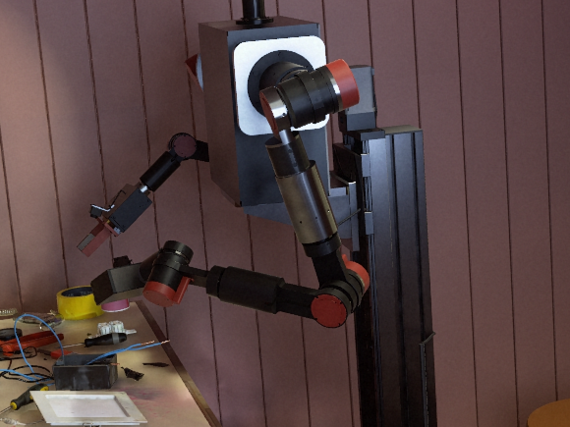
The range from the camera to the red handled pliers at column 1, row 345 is 263 cm.
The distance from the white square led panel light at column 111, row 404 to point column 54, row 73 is 105 cm.
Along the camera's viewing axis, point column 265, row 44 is 219 cm out.
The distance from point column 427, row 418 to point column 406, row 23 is 114 cm.
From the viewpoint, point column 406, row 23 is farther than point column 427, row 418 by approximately 77 cm.
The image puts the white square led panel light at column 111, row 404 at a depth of 227 cm.
